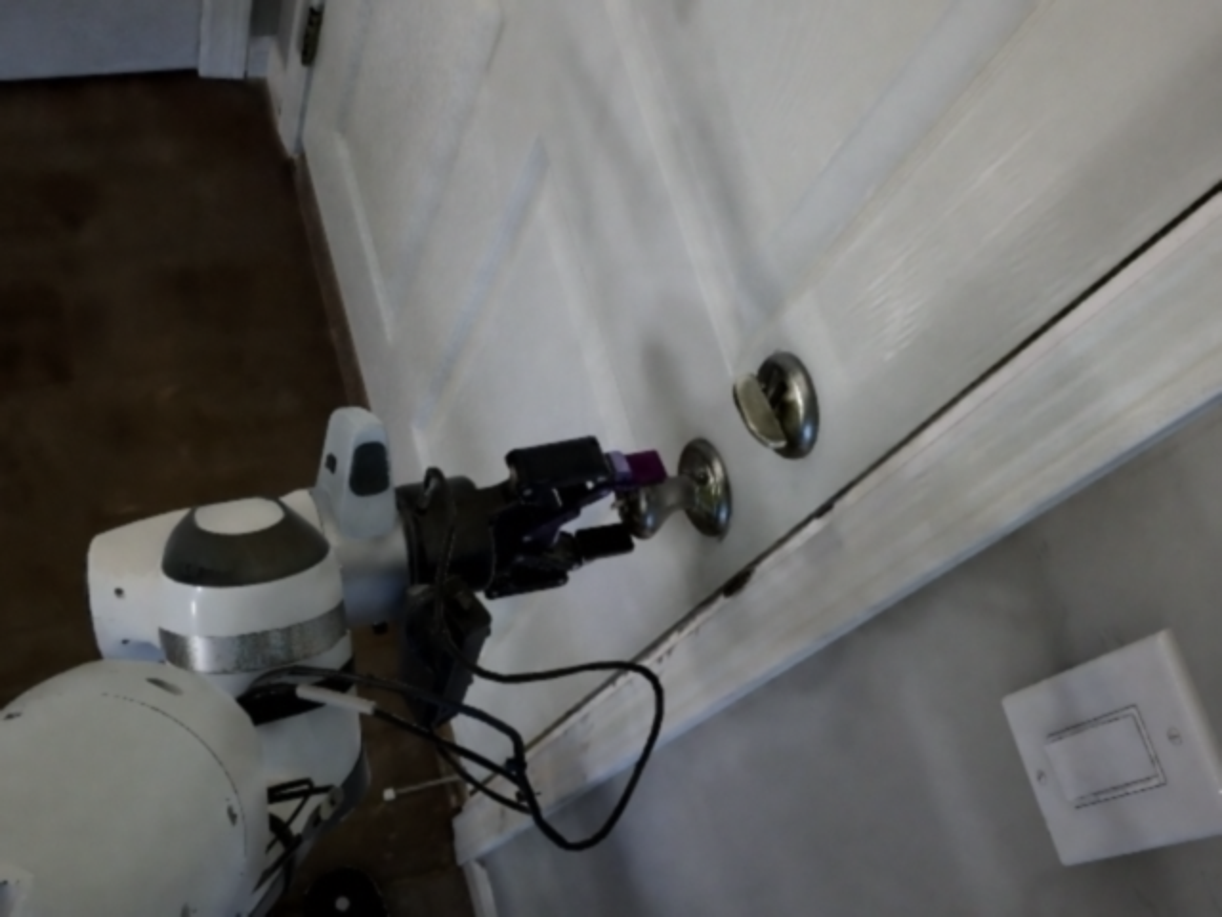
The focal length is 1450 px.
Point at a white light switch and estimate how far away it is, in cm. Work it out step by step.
Location: (1127, 759)
Edge pixels: (1090, 728), (1111, 788)
Apparent size = sqrt((1111 - 1090)^2 + (788 - 728)^2) = 64 px
Physical size ≈ 2.6 cm
Depth = focal length * physical size / apparent size = 1450 * 2.6 / 64 = 58.9 cm
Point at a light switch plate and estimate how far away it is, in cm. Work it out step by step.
Location: (1163, 681)
Edge pixels: (1083, 663), (1156, 846)
Apparent size = sqrt((1156 - 1083)^2 + (846 - 663)^2) = 197 px
Physical size ≈ 7.9 cm
Depth = focal length * physical size / apparent size = 1450 * 7.9 / 197 = 58.1 cm
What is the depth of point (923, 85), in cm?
68.7
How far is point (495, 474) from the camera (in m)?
1.416
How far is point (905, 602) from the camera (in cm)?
75.5
